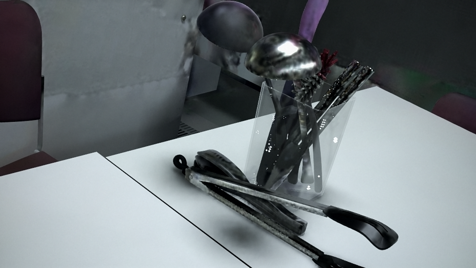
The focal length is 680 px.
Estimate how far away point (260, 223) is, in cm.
90.5
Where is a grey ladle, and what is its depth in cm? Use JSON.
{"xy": [230, 24], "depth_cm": 84.2}
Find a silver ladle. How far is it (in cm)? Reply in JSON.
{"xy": [284, 63], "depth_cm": 74.8}
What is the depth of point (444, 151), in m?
1.27
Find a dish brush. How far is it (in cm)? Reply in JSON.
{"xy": [314, 81], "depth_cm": 85.8}
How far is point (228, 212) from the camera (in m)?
0.92
